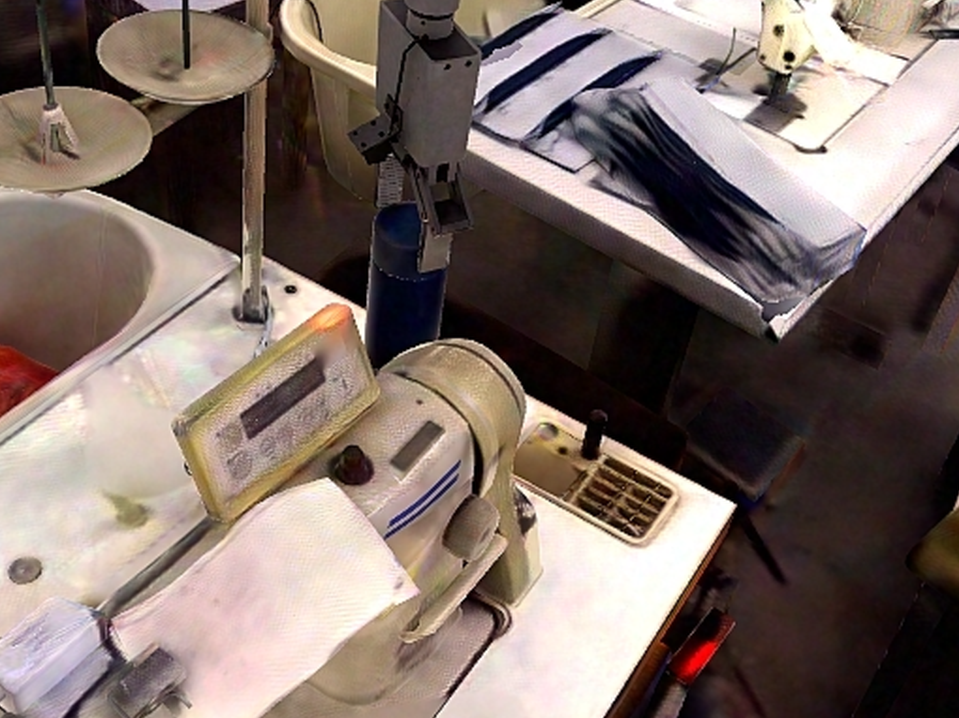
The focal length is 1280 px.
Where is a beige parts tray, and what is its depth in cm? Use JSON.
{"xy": [555, 472], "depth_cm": 111.8}
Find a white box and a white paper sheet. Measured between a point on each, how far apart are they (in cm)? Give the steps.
White box: at (38, 636), depth ≈ 67.0 cm
White paper sheet: at (252, 634), depth ≈ 71.4 cm
Gap across the image ≈ 10.5 cm
Depth gap = 71.4 - 67.0 = 4.4 cm
Total distance = √(gap across the image² + depth gap²) = √(10.5² + 4.4²) = 11.4 cm
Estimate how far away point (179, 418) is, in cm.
75.8
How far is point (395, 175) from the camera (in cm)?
107.4
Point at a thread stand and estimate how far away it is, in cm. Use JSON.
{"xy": [93, 134], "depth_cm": 88.1}
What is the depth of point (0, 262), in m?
1.383
